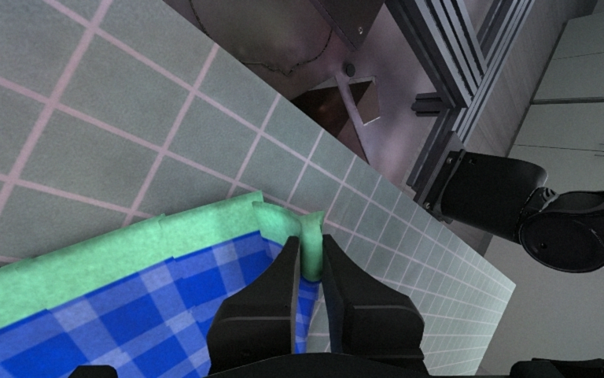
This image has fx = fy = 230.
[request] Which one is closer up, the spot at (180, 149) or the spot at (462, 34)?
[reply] The spot at (180, 149)
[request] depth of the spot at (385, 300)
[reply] 7.0cm
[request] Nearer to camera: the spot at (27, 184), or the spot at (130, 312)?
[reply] The spot at (27, 184)
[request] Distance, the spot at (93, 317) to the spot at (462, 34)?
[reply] 43.9cm
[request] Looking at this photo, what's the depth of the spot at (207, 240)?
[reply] 15.5cm
